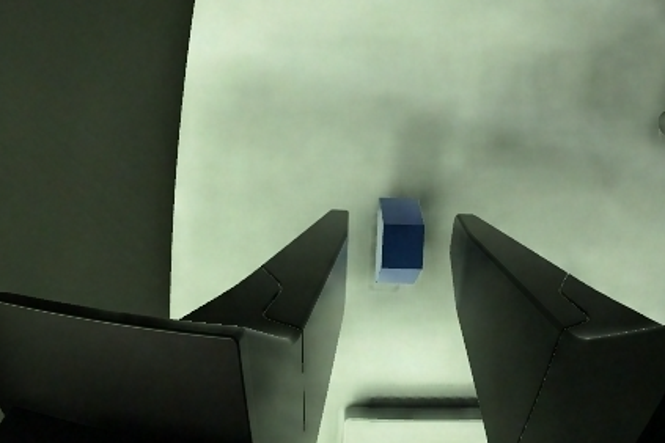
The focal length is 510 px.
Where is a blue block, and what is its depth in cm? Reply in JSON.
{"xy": [409, 239], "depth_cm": 10.6}
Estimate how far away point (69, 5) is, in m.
0.146
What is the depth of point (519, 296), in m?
0.070
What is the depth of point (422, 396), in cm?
12.8
